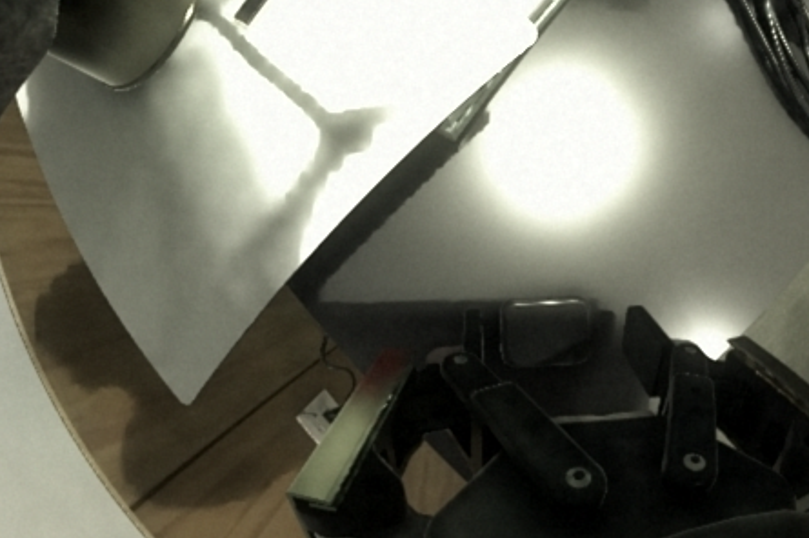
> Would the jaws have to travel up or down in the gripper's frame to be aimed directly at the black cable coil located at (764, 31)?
It's up.
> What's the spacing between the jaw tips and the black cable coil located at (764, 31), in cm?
My estimate: 20.3 centimeters.
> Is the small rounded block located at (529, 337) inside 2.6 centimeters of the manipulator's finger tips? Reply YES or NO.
YES.
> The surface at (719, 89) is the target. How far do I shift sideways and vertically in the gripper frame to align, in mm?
It's 93 millimeters to the right and 111 millimeters up in the gripper's frame.
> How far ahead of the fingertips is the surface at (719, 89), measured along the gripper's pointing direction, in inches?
Still 1.7 inches.
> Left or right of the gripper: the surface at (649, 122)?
Confirmed: right.
